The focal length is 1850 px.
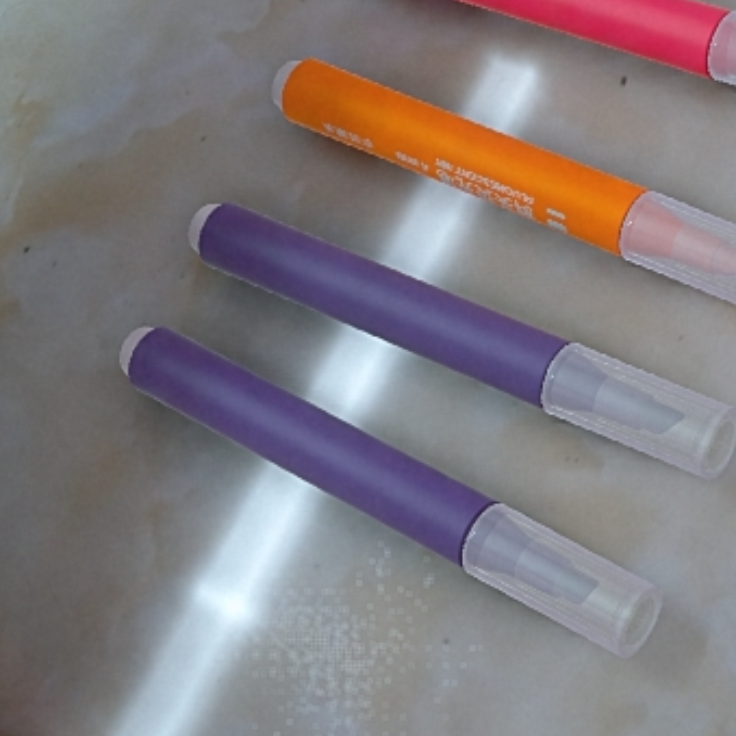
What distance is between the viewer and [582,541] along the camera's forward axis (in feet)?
1.198

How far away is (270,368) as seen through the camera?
410 mm

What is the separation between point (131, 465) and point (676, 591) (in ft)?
0.423

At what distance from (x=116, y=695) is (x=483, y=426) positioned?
96 mm

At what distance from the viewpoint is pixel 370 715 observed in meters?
0.369

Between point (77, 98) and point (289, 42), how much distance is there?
5.9 centimetres

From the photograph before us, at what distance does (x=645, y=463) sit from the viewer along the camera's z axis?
1.201 ft

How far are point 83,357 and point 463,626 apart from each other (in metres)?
0.119

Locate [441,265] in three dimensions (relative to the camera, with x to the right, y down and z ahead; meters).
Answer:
(0.016, -0.022, 0.403)

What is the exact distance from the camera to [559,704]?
35.4 centimetres

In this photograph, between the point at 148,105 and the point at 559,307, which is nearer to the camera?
the point at 559,307

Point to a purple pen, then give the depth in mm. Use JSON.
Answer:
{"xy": [252, 257], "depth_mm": 405}

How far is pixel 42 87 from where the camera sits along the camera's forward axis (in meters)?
0.471

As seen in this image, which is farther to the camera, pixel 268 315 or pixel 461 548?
pixel 268 315

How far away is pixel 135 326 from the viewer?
43.0cm

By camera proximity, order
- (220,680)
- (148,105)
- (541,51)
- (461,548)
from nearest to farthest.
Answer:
(461,548) < (220,680) < (541,51) < (148,105)

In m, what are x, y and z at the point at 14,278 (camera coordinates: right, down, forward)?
(-0.086, -0.022, 0.450)

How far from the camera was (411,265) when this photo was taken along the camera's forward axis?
40.6cm
